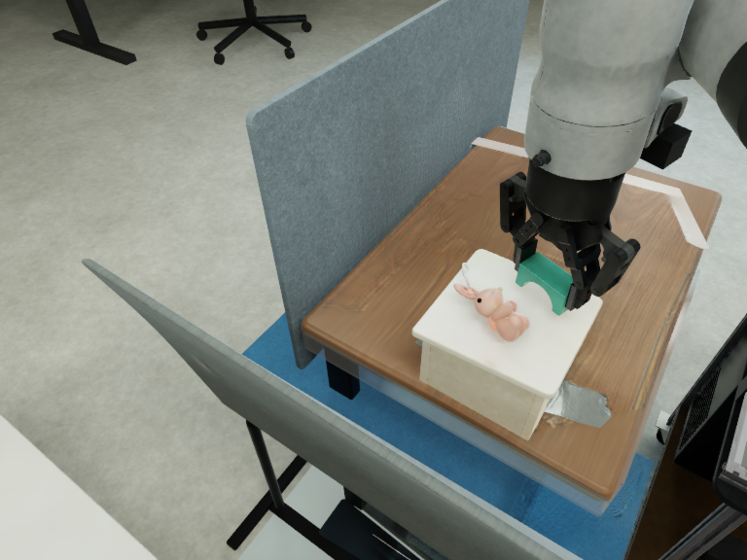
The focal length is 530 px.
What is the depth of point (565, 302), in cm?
52.1
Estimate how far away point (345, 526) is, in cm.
113.9
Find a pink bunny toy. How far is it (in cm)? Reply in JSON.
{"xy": [506, 323], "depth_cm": 50.2}
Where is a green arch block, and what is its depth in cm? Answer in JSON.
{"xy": [556, 280], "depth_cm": 52.7}
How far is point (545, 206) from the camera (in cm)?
43.5
